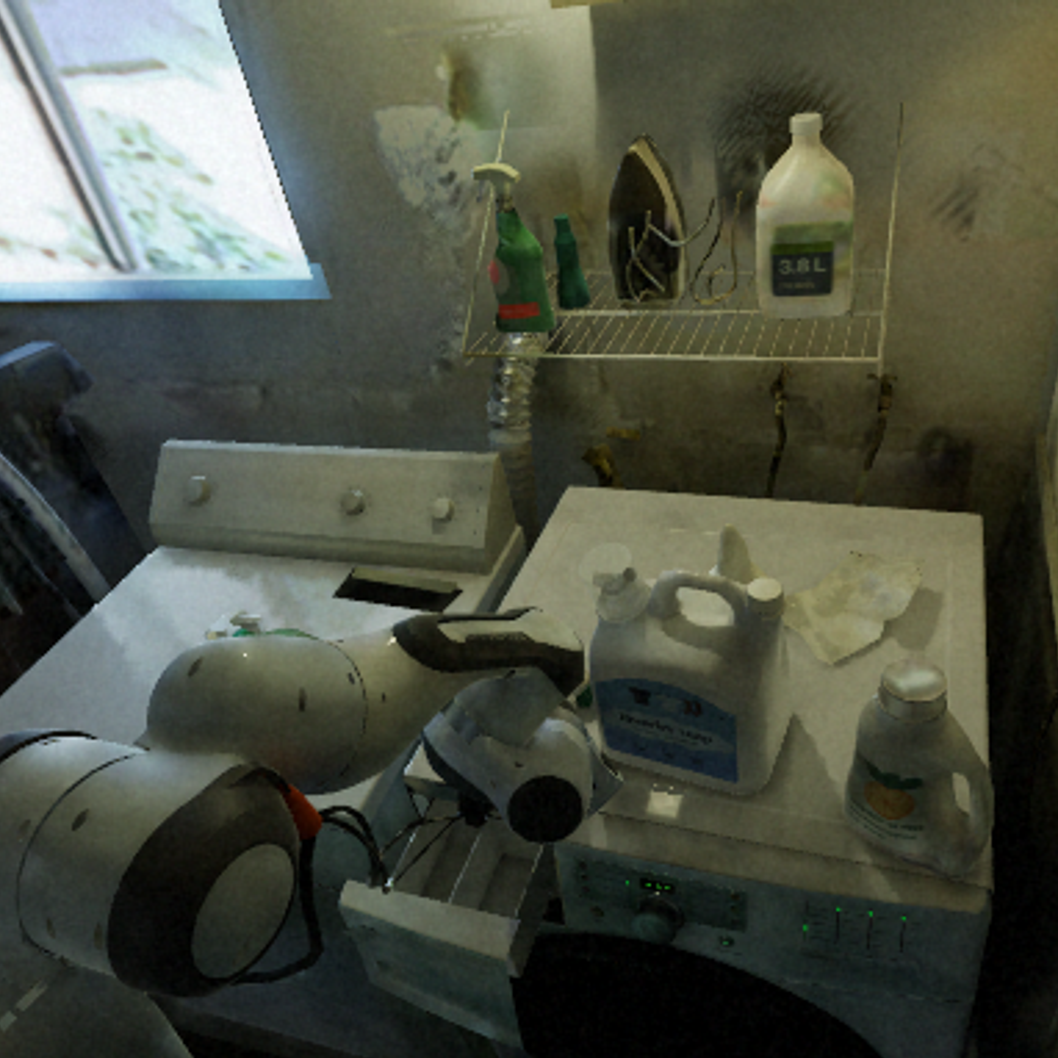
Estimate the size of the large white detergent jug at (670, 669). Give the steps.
True span ≈ 25.5 cm
Endpoints: (590, 647), (791, 703)
Apparent span = √((791 - 590)² + (703 - 647)²) = 209 px
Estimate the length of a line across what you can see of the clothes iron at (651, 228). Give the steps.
True span ≈ 22.5 cm
Endpoints: (626, 306), (672, 169)
Apparent span = √((672 - 626)² + (306 - 169)²) = 145 px
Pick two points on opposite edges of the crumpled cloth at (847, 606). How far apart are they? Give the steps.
True span ≈ 20.2 cm
Endpoints: (803, 636), (922, 557)
Apparent span = √((922 - 803)² + (636 - 557)²) = 143 px
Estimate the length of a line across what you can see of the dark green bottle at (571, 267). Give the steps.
True span ≈ 14.5 cm
Endpoints: (569, 219), (573, 309)
Apparent span = √((573 - 569)² + (309 - 219)²) = 90 px
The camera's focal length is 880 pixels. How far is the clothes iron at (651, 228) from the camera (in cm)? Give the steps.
Depth = focal length · true span / apparent span = 880 · 22.5 / 145 = 136.6 cm
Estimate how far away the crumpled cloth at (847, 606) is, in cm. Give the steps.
Depth = focal length · true span / apparent span = 880 · 20.2 / 143 = 124.3 cm
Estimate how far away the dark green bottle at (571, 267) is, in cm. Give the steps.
Depth = focal length · true span / apparent span = 880 · 14.5 / 90 = 141.8 cm
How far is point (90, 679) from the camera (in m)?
1.472
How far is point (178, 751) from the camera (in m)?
0.514
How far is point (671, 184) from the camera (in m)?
1.414
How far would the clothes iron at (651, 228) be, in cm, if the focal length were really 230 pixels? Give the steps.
Depth = focal length · true span / apparent span = 230 · 22.5 / 145 = 35.7 cm
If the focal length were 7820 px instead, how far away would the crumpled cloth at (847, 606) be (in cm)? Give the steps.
Depth = focal length · true span / apparent span = 7820 · 20.2 / 143 = 1104.6 cm
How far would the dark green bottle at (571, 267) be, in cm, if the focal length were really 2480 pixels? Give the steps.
Depth = focal length · true span / apparent span = 2480 · 14.5 / 90 = 399.6 cm
